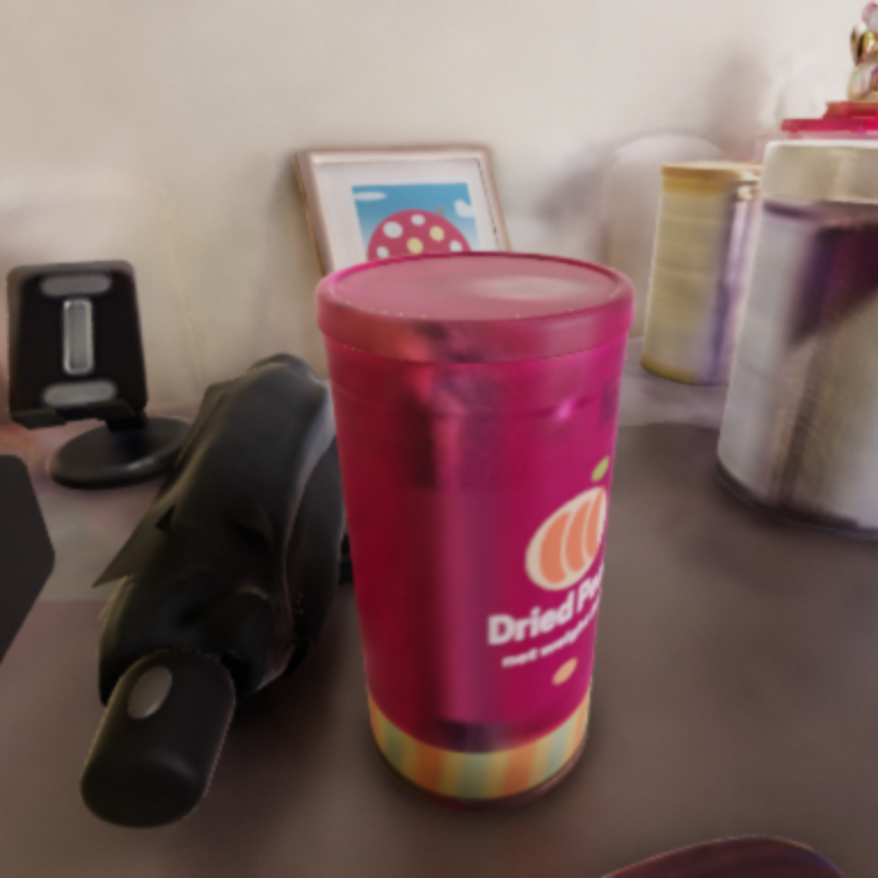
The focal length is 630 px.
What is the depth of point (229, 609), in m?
0.199
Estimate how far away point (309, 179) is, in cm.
44.1
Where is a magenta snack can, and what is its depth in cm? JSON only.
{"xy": [501, 483], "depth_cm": 14.5}
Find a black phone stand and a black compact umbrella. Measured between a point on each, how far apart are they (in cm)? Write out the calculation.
Black phone stand: pixel (58, 380), depth ≈ 35.2 cm
Black compact umbrella: pixel (172, 661), depth ≈ 18.4 cm
Gap across the image ≈ 17.6 cm
Depth gap = 35.2 − 18.4 = 16.8 cm
Straight-line distance = √(gap across the image² + depth gap²) = √(17.6² + 16.8²) = 24.3 cm
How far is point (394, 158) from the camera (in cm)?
46.7
